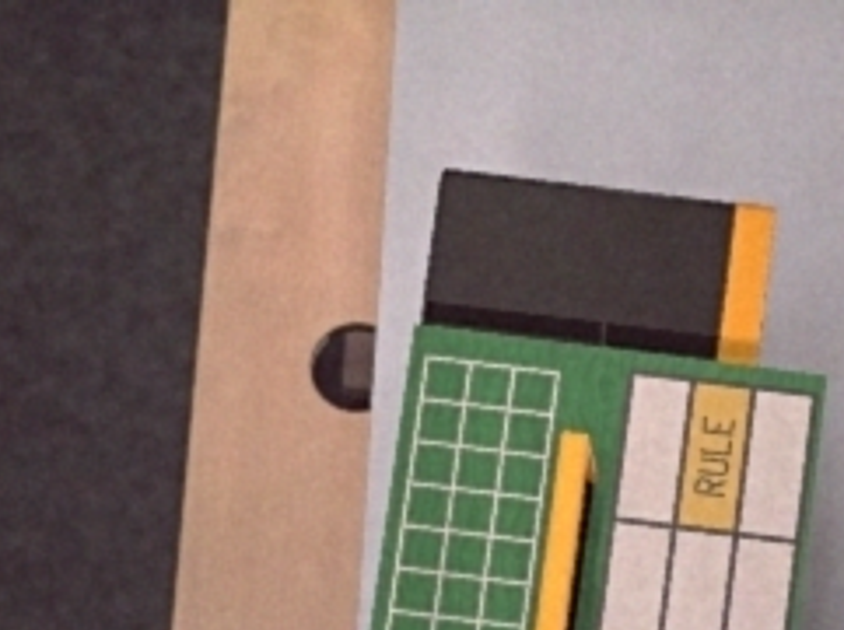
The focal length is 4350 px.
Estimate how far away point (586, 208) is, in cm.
200.6
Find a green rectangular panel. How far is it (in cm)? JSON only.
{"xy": [677, 551], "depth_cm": 195.9}
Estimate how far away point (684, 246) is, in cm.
200.2
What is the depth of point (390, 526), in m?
1.96
